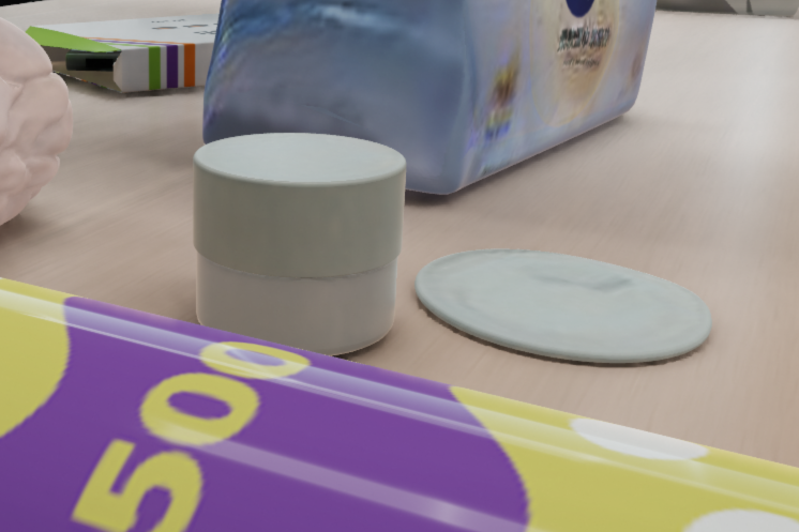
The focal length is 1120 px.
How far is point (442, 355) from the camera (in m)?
0.276
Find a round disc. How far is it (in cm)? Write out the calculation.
Location: (621, 315)
Edge pixels: (414, 281), (709, 331)
Size in pixels = √((709 − 414)² + (331 − 281)²) = 299 px
Real size ≈ 7.7 cm
Distance = focal length × real size ÷ size in pixels = 1120 × 7.7 ÷ 299 = 28.8 cm
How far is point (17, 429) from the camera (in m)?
0.112
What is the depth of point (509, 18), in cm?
40.8
